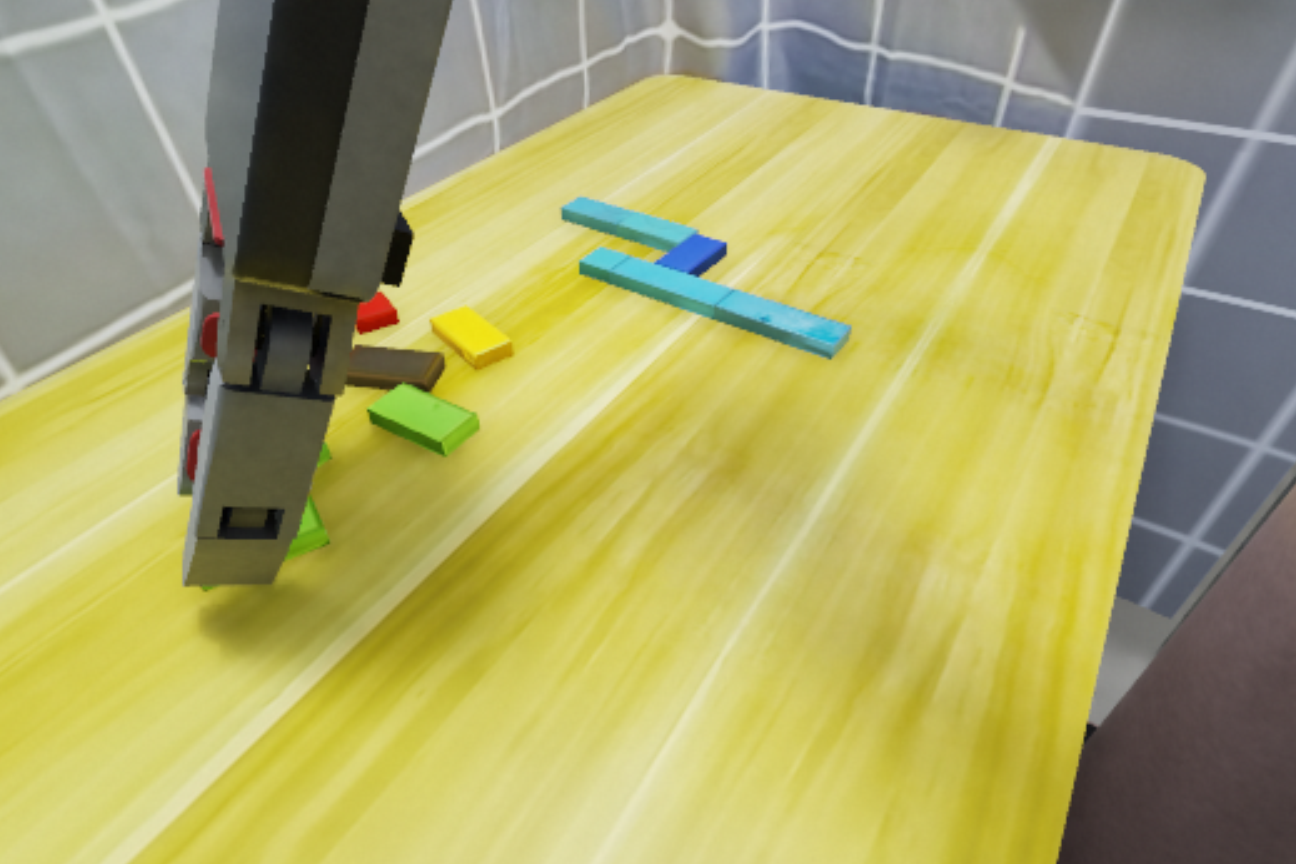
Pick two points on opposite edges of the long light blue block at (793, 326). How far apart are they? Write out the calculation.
True span ≈ 9.0 cm
Opposite edges: (719, 302), (846, 344)
Span in the image = √((846 - 719)² + (344 - 302)²) = 134 px
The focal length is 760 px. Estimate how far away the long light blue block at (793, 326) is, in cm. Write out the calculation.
Distance = focal length · true span / span in the image = 760 · 9.0 / 134 = 51.0 cm
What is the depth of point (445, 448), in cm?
41.6
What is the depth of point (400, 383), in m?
0.460
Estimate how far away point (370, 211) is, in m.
0.222
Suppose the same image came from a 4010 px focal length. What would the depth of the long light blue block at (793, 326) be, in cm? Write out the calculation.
Distance = focal length · true span / span in the image = 4010 · 9.0 / 134 = 269.3 cm
